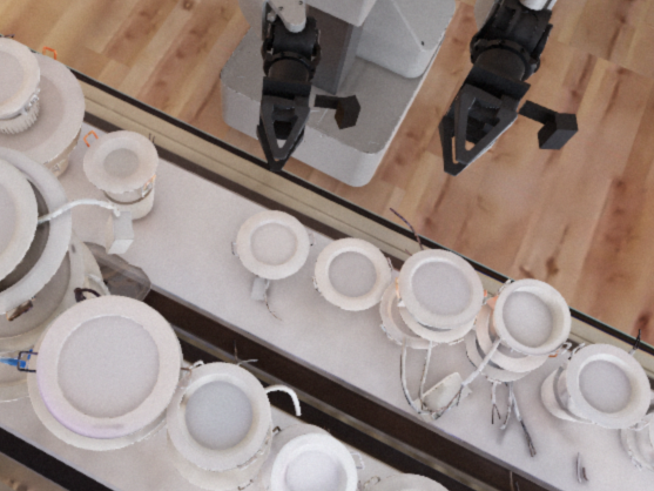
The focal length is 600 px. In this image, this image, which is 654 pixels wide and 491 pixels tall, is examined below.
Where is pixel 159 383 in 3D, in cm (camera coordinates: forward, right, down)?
(47.4, -13.9, 11.4)

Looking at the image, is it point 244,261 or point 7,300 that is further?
point 244,261

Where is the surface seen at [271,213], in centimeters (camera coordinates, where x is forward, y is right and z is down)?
(77.4, -7.3, -4.1)

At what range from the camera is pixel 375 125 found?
1640 millimetres

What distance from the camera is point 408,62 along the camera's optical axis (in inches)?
65.25

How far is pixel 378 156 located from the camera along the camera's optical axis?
1638 mm

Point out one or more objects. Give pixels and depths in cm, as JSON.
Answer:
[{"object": "small white round downlight", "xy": [276, 249], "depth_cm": 75.9}]

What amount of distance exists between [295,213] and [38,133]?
1.191ft

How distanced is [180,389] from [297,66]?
1.697 ft

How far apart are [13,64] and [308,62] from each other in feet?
1.288

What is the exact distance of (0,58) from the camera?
2.141ft

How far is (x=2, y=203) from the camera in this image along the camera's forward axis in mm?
506

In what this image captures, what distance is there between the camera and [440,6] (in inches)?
64.97

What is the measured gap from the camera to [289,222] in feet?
2.529

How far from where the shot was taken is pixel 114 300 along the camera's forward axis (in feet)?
1.599

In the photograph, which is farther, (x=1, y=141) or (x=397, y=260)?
(x=397, y=260)

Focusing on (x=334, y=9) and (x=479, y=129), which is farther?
(x=334, y=9)

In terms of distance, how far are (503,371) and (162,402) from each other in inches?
17.51
